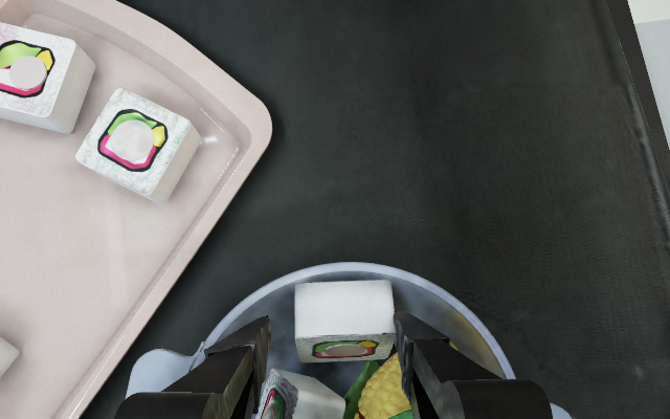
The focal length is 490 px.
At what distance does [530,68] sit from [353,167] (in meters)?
0.106

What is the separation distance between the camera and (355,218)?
0.233 m

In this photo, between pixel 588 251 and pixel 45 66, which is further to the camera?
pixel 588 251

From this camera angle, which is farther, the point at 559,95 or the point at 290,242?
the point at 559,95

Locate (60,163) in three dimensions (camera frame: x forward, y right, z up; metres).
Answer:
(0.229, -0.129, 0.021)

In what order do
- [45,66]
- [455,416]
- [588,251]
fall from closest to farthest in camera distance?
[455,416], [45,66], [588,251]

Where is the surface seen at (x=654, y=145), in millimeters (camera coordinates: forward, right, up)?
(247, 161, 32)

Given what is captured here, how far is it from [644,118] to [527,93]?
0.061 metres

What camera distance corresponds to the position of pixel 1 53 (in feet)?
0.702

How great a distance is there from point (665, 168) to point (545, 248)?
7.7 centimetres

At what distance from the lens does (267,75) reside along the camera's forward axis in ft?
0.800

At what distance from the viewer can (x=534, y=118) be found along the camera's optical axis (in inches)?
9.72

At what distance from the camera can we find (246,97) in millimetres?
227

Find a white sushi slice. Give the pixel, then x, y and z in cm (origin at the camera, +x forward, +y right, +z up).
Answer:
(345, 308), at (18.0, 0.4, -3.6)

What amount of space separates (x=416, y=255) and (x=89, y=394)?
0.152 m

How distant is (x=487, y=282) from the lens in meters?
0.231

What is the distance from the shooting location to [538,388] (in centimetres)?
11.4

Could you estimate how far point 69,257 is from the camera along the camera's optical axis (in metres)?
0.222
